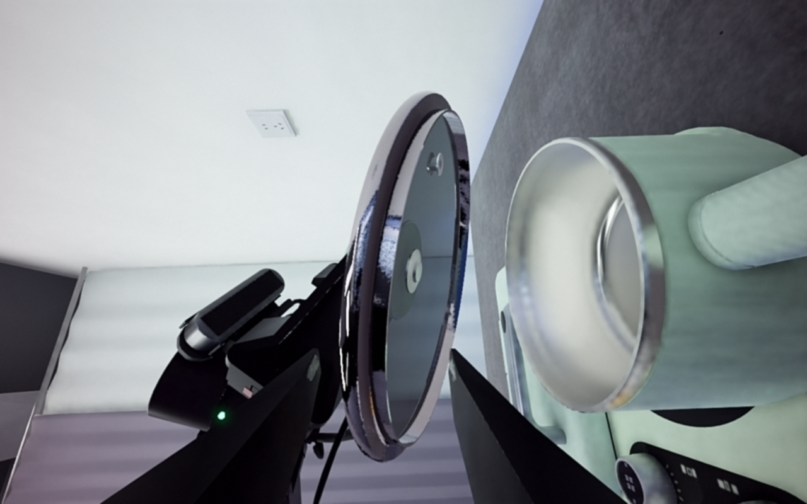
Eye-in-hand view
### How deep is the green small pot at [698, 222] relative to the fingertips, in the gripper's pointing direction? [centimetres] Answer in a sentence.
Along the tool axis, the green small pot at [698, 222] sits beyond the tool tip by 2.8 cm.

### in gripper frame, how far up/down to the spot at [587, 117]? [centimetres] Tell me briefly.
Move 9.3 cm up.

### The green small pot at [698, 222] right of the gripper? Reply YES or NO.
YES

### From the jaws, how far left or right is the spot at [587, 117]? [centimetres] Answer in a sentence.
Relative to the jaws, the side-to-side position of the spot at [587, 117] is 23.2 cm to the right.

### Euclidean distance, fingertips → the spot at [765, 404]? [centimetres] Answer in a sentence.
From the end effector fingertips to the spot at [765, 404] it is 19.1 cm.

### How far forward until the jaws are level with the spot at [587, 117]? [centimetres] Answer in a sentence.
The forward offset of the spot at [587, 117] from the gripper's fingertips along the gripper's axis is 32.8 cm.

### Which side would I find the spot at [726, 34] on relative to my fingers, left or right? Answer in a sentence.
Horizontally, the spot at [726, 34] is offset from the gripper to the right.

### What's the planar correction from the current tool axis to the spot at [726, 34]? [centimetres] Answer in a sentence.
Move the gripper 23.3 cm to the right and 13.9 cm up.

